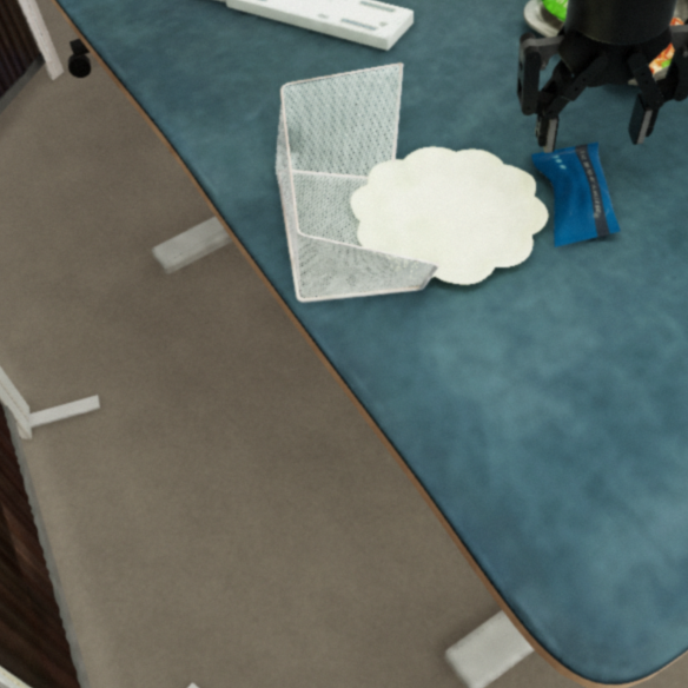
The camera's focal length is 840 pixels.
far object the white folded laptop stand at pixel (372, 31) vs the blue snack packet at pixel (582, 192):
The white folded laptop stand.
far object the point at (213, 55) vs the white wire mesh stand at pixel (292, 247):
The point at (213, 55).
camera range to the white scalloped mat at pixel (435, 222):
76 centimetres.
the point at (527, 481) camera distance:
60 centimetres.
farther from camera (the point at (549, 83) vs the point at (627, 28)):
The point at (549, 83).
